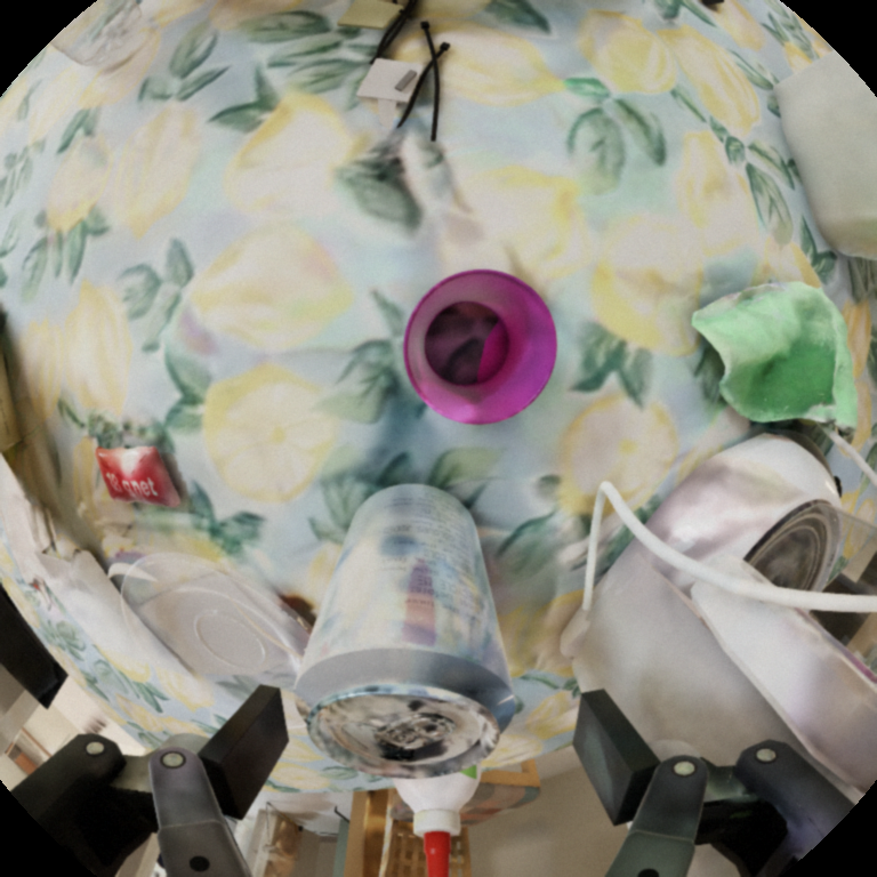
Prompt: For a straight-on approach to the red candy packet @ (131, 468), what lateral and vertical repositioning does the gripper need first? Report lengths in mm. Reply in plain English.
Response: Adjust 175mm left and 72mm up.

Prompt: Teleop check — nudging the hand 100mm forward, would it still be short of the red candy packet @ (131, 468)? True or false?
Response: False.

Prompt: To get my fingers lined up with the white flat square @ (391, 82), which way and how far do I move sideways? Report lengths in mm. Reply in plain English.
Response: Probably 21mm left.

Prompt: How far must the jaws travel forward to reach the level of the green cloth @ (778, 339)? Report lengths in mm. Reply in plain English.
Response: 34mm.

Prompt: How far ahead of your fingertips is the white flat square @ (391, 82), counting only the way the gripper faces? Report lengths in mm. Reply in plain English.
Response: Estimated 8mm.

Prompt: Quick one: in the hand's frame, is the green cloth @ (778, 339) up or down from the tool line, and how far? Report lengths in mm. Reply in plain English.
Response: The gripper should go 141mm up.

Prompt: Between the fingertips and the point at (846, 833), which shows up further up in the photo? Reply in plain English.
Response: In the photo, the fingertips appear further up.

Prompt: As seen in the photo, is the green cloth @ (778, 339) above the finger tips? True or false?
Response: True.

